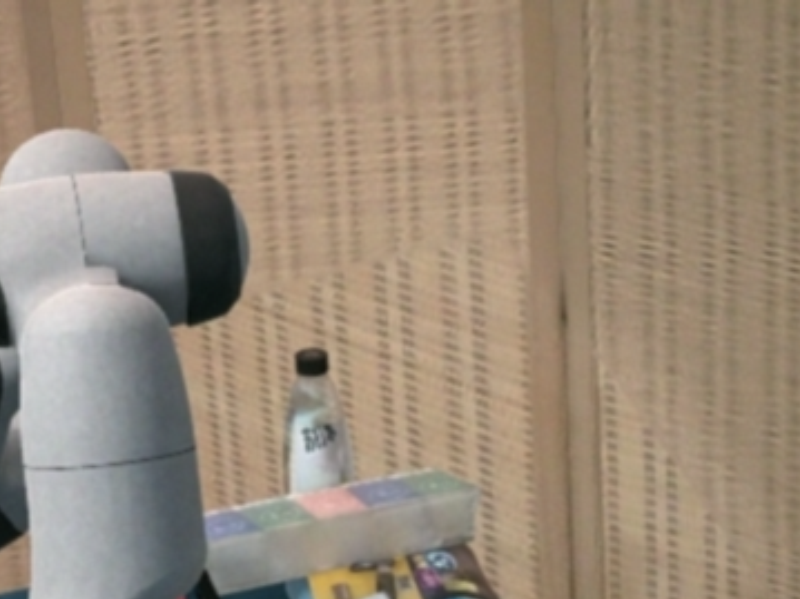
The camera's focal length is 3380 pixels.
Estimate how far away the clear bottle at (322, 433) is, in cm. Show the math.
Actual span: about 5.7 cm
Edge pixels: (285, 433), (349, 433)
Apparent span = 349 - 285 = 64 px
Distance = focal length * actual span / apparent span = 3380 * 5.7 / 64 = 301.0 cm
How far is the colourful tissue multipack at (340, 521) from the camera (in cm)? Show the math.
Actual span: about 7.6 cm
Edge pixels: (333, 485), (350, 565)
Apparent span = sqrt((350 - 333)^2 + (565 - 485)^2) = 82 px
Distance = focal length * actual span / apparent span = 3380 * 7.6 / 82 = 313.3 cm
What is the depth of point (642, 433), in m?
3.708
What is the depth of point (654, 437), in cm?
369.8
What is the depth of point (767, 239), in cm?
347.5
